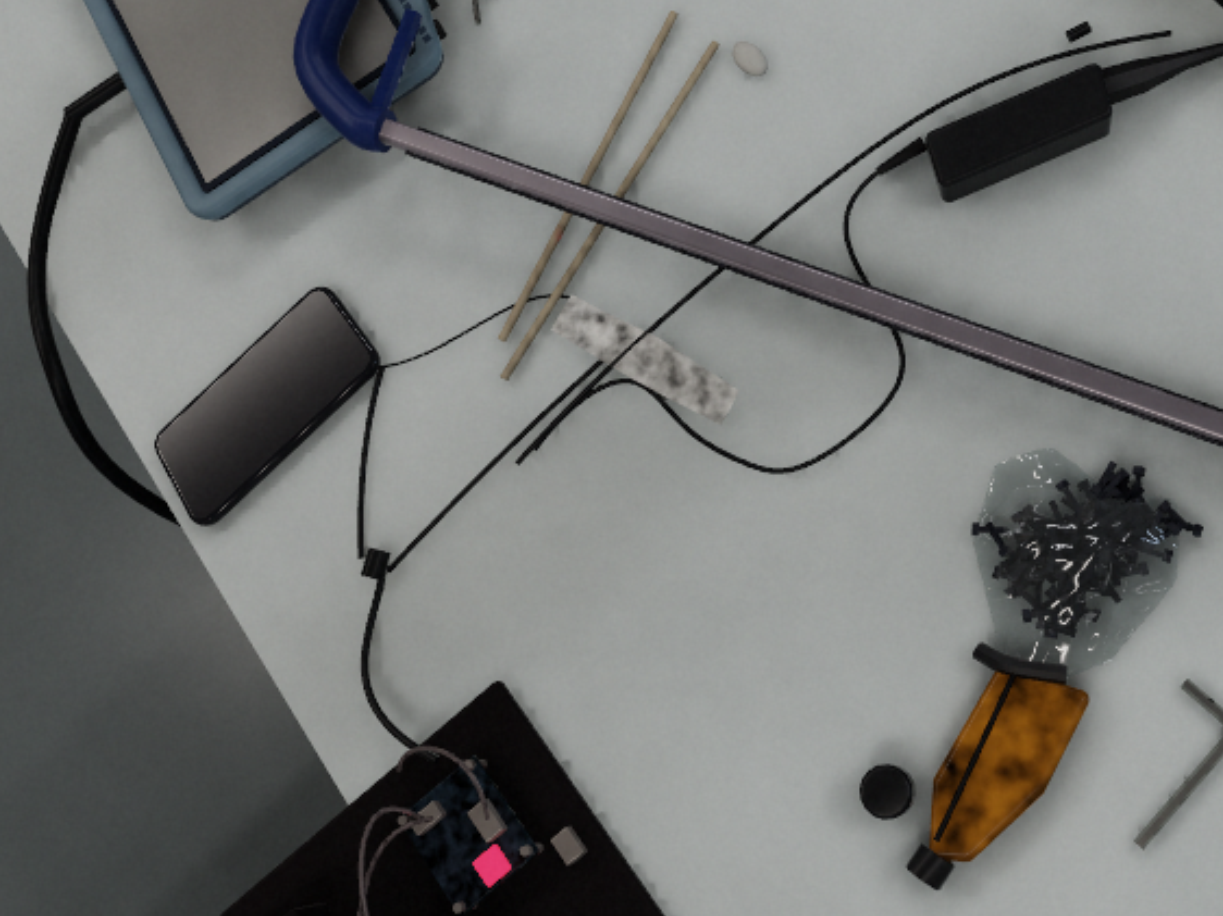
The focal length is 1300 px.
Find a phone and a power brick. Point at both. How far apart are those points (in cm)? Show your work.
Phone: pixel (205, 436), depth ≈ 83.1 cm
Power brick: pixel (1043, 112), depth ≈ 75.0 cm
Gap across the image ≈ 55.3 cm
Depth gap = 83.1 − 75.0 = 8.1 cm
Straight-line distance = √(gap across the image² + depth gap²) = √(55.3² + 8.1²) = 55.9 cm
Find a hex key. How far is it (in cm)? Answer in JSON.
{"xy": [1189, 688], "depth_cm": 67.4}
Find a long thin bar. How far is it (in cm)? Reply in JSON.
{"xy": [342, 109], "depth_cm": 81.1}
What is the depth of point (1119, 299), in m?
0.742
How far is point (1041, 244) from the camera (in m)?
0.760
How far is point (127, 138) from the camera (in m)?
0.919
